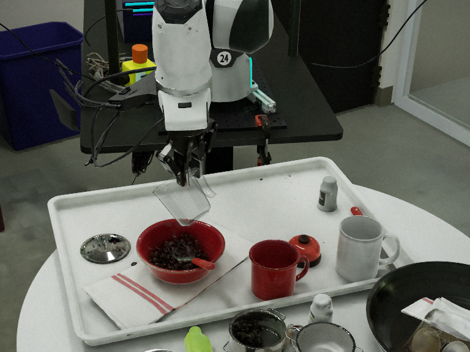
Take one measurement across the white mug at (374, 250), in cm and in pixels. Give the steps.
Physical size ≈ 12.2 cm
Endpoints: (337, 246), (400, 253)
Size in the image = √((400 - 337)² + (253 - 246)²) = 63 px
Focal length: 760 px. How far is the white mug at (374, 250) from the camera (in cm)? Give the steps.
Distance = focal length · physical size / size in the image = 760 · 12.2 / 63 = 147.2 cm
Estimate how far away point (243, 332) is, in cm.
127.0
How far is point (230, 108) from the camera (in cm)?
186.5
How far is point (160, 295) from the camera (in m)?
1.357
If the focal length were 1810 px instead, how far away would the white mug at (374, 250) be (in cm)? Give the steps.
Distance = focal length · physical size / size in the image = 1810 · 12.2 / 63 = 350.5 cm
